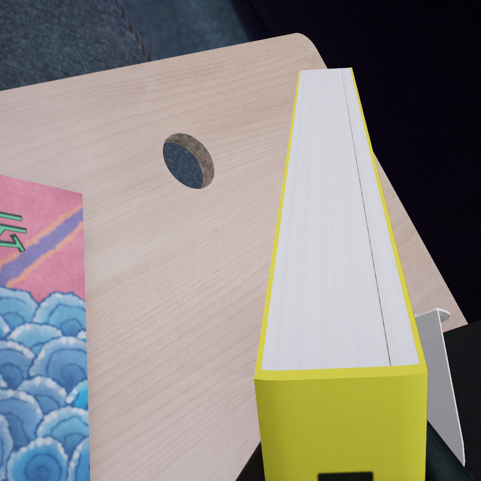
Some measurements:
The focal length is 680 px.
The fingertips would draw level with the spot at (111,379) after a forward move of 26.3 centimetres.
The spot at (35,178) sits 39.5 centimetres from the gripper's fingertips.
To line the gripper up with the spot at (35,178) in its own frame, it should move 18.4 centimetres to the left and 9.5 centimetres down.
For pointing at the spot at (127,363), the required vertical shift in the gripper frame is down.
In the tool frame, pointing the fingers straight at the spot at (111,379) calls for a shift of 13.2 centimetres to the left and 20.0 centimetres down.
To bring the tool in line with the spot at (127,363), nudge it left.
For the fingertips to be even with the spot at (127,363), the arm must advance 27.7 centimetres.
